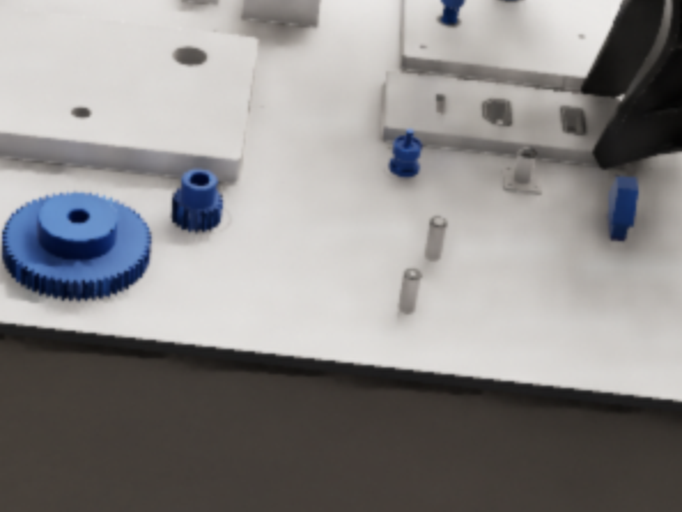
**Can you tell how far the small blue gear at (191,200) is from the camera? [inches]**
~31.9in

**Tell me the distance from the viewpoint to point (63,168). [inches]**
~33.1in

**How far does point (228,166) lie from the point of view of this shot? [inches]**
~33.1in

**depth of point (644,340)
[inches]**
~31.3in

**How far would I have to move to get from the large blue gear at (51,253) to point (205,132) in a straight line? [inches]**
~4.3in

